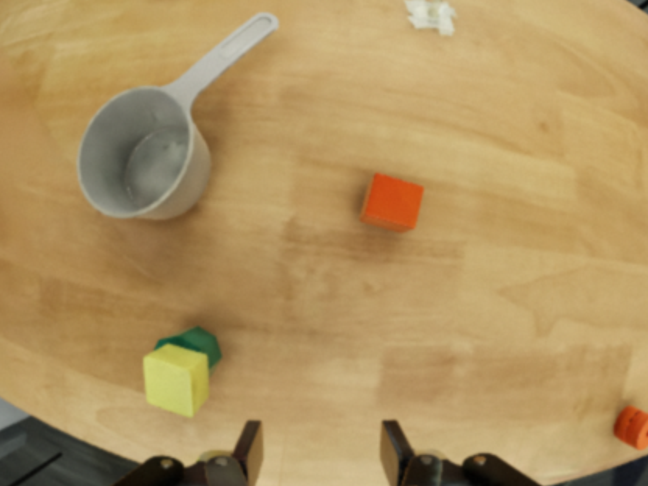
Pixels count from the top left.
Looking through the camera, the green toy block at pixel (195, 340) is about 8 in away.
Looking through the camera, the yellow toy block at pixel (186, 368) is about 6 in away.
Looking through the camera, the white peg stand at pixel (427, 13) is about 10 in away.
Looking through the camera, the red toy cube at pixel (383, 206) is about 8 in away.
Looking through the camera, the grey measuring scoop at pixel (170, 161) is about 9 in away.
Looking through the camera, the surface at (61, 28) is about 10 in away.
